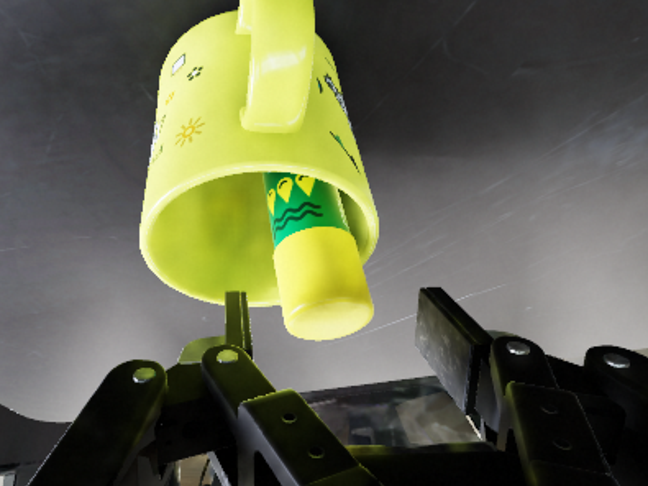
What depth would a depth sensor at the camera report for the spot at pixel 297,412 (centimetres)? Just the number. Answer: 9.1
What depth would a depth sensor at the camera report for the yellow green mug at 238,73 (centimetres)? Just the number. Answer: 17.4
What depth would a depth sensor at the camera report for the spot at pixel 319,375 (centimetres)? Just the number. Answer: 53.8
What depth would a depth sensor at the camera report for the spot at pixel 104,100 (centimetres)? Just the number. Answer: 22.7
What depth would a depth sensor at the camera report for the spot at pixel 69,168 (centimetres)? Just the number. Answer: 25.7
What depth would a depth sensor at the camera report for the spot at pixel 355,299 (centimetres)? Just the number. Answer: 16.6
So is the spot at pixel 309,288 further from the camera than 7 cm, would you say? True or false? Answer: True.
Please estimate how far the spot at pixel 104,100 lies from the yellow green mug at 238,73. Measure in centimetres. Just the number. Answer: 9.3
